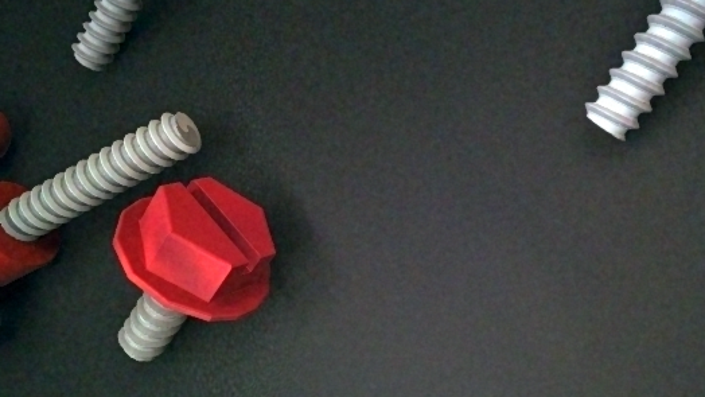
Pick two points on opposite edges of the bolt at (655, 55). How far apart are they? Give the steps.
Actual span: about 1.0 cm
Edge pixels: (635, 40), (676, 71)
Span in the image = sqrt((676 - 635)^2 + (71 - 40)^2) = 51 px
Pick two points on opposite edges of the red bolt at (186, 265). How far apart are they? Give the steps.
Actual span: about 2.9 cm
Edge pixels: (154, 196), (212, 321)
Span in the image = sqrt((212 - 154)^2 + (321 - 196)^2) = 138 px
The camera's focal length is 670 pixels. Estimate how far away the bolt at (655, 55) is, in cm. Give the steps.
Distance from the camera = focal length * actual span / span in the image = 670 * 1.0 / 51 = 13.1 cm
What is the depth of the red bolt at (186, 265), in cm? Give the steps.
Distance from the camera = focal length * actual span / span in the image = 670 * 2.9 / 138 = 14.1 cm
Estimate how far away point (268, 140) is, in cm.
17.7
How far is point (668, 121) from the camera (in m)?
0.137
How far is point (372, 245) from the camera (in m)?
0.156
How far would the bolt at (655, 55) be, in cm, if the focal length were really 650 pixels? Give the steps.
Distance from the camera = focal length * actual span / span in the image = 650 * 1.0 / 51 = 12.7 cm
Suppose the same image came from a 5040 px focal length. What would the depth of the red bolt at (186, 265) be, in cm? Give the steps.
Distance from the camera = focal length * actual span / span in the image = 5040 * 2.9 / 138 = 105.9 cm
